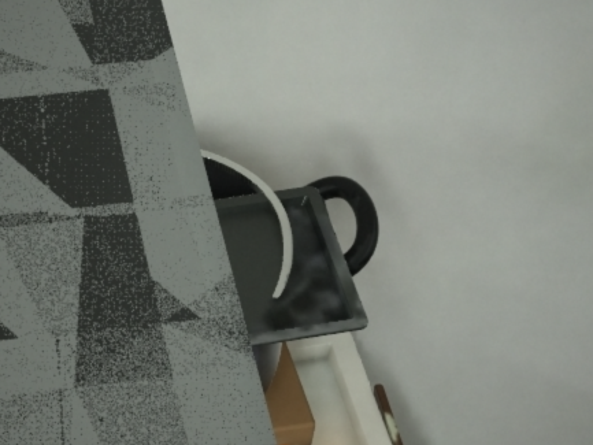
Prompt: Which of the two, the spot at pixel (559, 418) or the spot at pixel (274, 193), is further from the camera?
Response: It would be the spot at pixel (559, 418).

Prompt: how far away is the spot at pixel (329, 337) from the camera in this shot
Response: 2.70 metres.

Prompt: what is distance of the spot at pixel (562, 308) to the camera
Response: I'd estimate 2.79 metres.

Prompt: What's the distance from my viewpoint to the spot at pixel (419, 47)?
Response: Maybe 2.53 metres.

